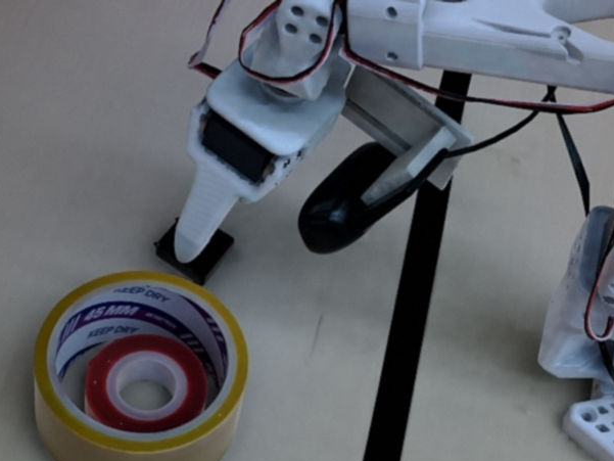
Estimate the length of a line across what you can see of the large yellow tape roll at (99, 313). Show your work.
Real size ≈ 9.2 cm
Edges: (34, 380), (245, 380)
Size in pixels = 245 − 34 = 211 px
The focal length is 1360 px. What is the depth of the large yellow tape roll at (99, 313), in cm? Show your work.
Distance = focal length × real size / size in pixels = 1360 × 9.2 / 211 = 59.3 cm
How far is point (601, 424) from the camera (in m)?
0.658
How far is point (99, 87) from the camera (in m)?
0.754
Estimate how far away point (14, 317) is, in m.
0.657
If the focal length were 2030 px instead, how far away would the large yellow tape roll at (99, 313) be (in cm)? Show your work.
Distance = focal length × real size / size in pixels = 2030 × 9.2 / 211 = 88.5 cm
